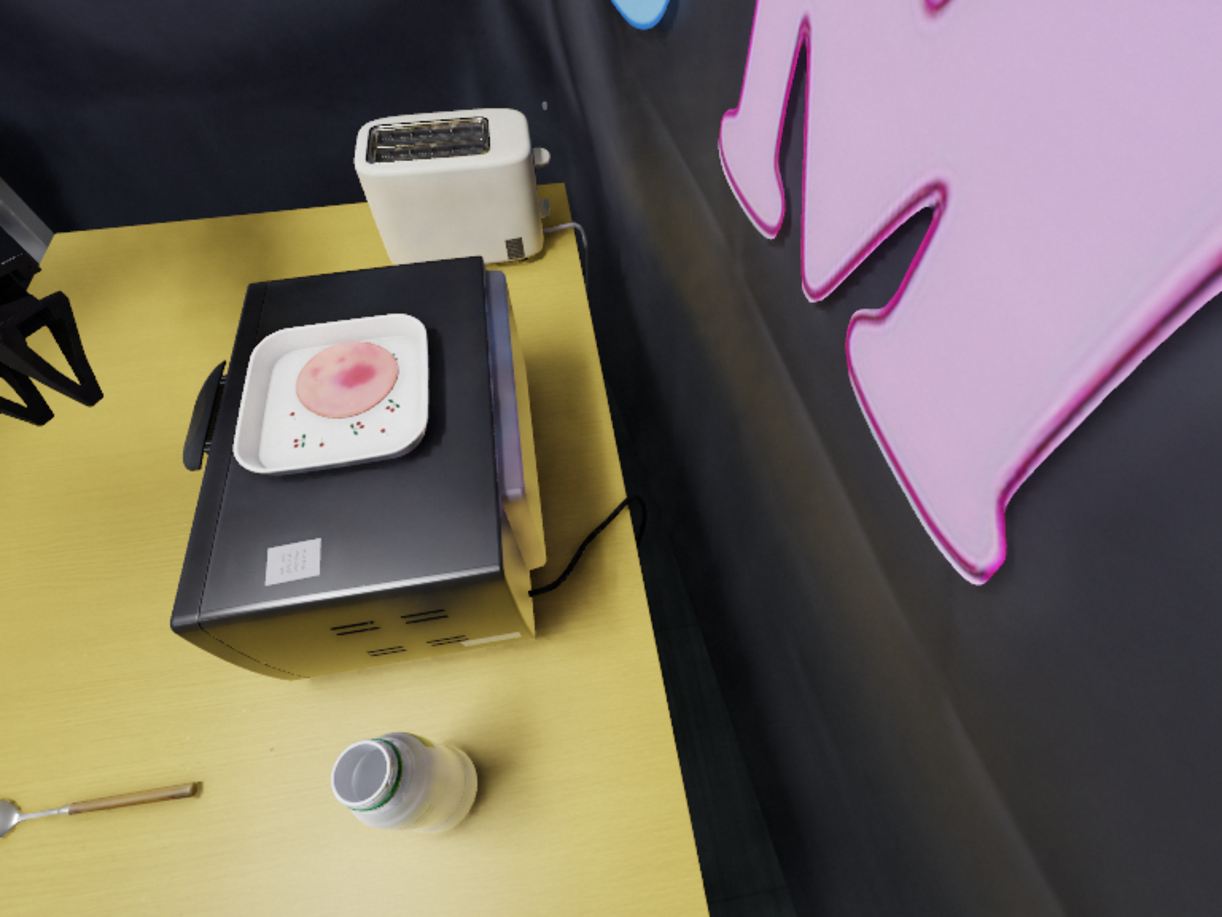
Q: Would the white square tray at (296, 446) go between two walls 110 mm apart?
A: No.
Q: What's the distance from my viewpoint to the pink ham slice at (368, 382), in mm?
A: Maybe 499 mm.
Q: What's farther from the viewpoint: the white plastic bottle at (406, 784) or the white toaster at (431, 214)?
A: Looks like the white toaster.
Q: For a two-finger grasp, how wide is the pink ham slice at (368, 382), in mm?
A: I'd say 83 mm.
